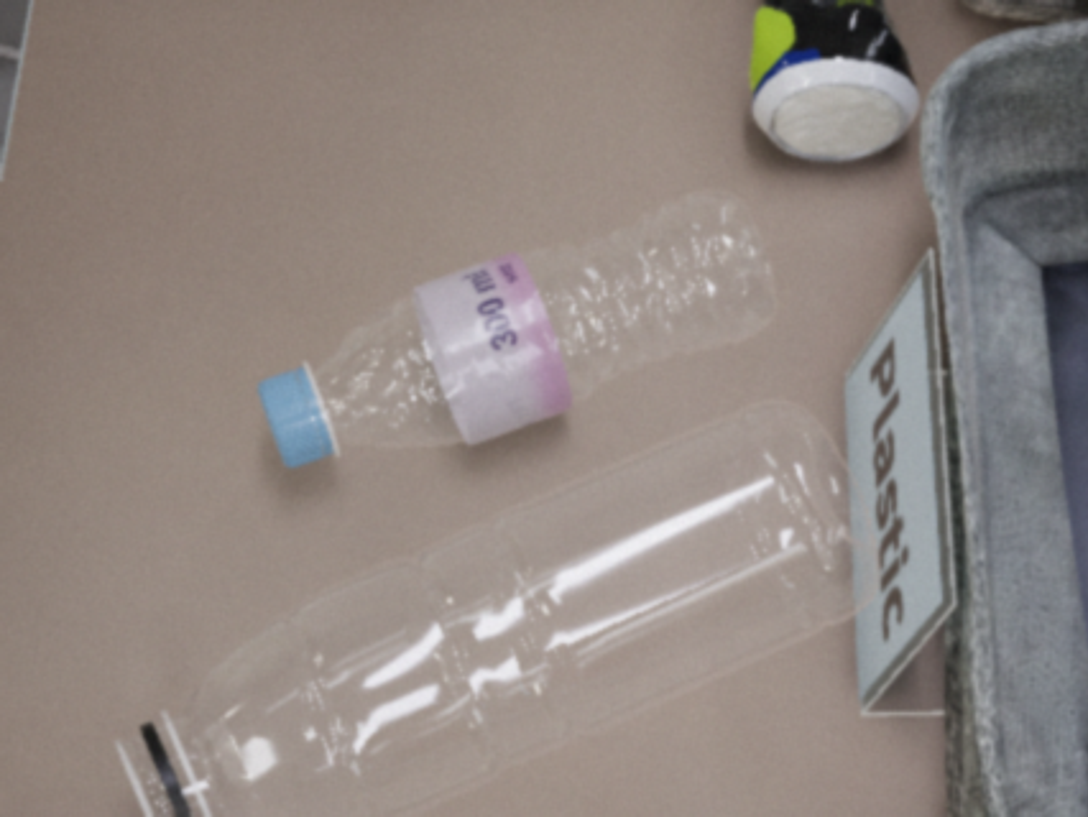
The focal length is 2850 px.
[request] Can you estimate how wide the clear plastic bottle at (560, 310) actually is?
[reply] About 5.4 cm, judging by the image.
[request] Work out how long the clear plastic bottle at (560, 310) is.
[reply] About 15.1 cm, I think.
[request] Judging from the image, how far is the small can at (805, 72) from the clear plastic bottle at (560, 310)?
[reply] The distance is about 12.1 cm.
